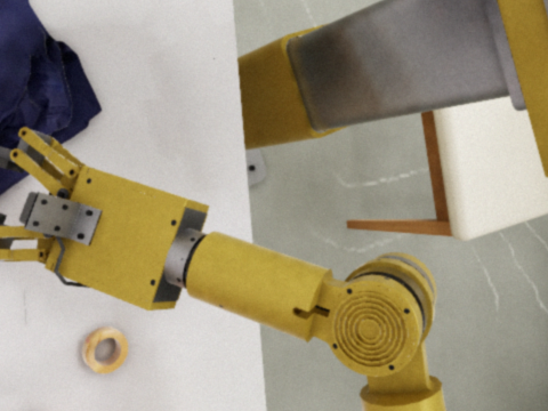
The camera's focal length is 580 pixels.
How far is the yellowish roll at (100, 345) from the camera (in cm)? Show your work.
Real size ≈ 4.7 cm
Edges: (89, 334), (120, 365)
Size in pixels = √((120 - 89)² + (365 - 334)²) = 44 px
Depth = focal length × real size / size in pixels = 580 × 4.7 / 44 = 62.0 cm
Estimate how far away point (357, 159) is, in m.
1.863
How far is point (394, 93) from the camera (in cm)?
71.0
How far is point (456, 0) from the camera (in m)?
0.594
